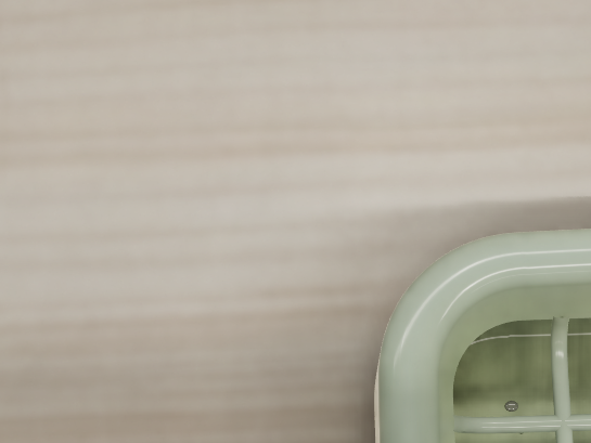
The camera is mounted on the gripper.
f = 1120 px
1. Is the spot at pixel [38, 437] less than 37 cm out from the lens? Answer yes or no.
Yes.
2. Tell me the distance between the camera and the spot at pixel [264, 278].
About 18.8 cm.
3. Guess how far the spot at pixel [176, 124] is from the lens.
About 19.7 cm.
4. Where along the depth axis is the spot at pixel [200, 215], counting from the camera?
About 19.2 cm.
